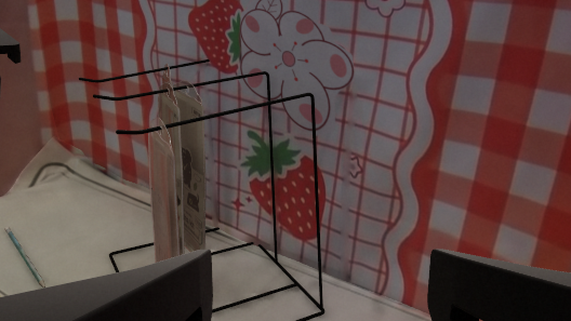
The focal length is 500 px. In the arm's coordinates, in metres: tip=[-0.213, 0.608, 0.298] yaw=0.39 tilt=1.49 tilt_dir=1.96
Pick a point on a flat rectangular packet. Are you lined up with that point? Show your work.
Flat rectangular packet: pixel (159, 144)
Where the gripper would land if lowered vertically: below the picture
Gap right in the picture: about -0.120 m
Gap up in the picture: about 0.344 m
Picture right, in the arm's axes = (cos(yaw), sin(yaw)) = (cos(0.39), sin(0.39)) = (0.925, 0.380)
Picture up, in the arm's axes = (-sin(yaw), cos(yaw)) = (-0.380, 0.925)
Move = gap right * picture right + gap up * picture up = -0.120 * (0.925, 0.380) + 0.344 * (-0.380, 0.925) = (-0.242, 0.273) m
New position = tip + move = (-0.213, 0.608) + (-0.242, 0.273) = (-0.455, 0.881) m
Distance to move = sqrt((-0.242)^2 + 0.273^2) = 0.365 m
Lined up (within 0.02 m)? 0.365 >= 0.02, so no
